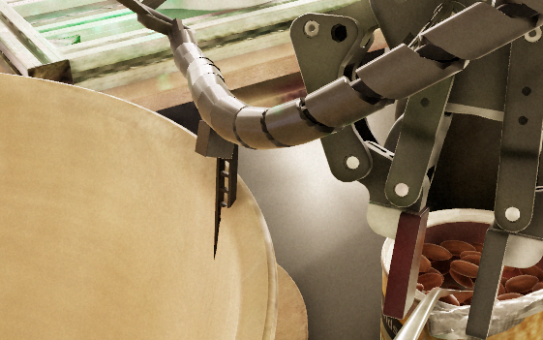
**Not the pixel distance, the real one: how far is point (17, 280) from point (473, 38)? I need it in inches. Answer in JSON.**
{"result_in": 10.1}

**Find the depth of point (80, 199). I need it in inches. Answer in JSON.**
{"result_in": 12.7}

**Tell me the distance from the camera to point (242, 80). I need it in inches. Answer in JSON.**
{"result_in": 31.7}

